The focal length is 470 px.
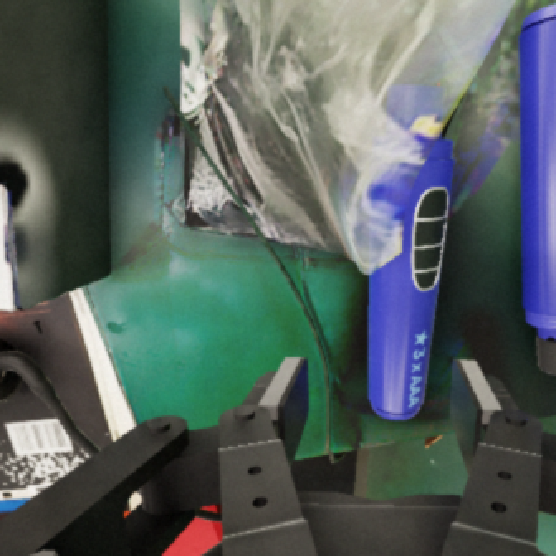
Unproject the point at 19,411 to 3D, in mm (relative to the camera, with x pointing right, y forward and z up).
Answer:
(-157, 334, -87)

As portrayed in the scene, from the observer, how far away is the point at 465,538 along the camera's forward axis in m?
0.059

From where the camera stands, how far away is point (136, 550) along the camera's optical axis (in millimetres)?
102

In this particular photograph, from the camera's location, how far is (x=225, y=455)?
90 millimetres

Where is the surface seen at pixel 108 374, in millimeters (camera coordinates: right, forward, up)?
(-99, 315, -62)

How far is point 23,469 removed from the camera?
1.128ft

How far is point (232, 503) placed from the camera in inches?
3.01

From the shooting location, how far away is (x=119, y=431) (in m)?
0.323

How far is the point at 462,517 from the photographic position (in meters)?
0.066

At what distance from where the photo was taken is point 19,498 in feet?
1.151

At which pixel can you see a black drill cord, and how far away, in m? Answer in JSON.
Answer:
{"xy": [30, 368], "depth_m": 0.293}
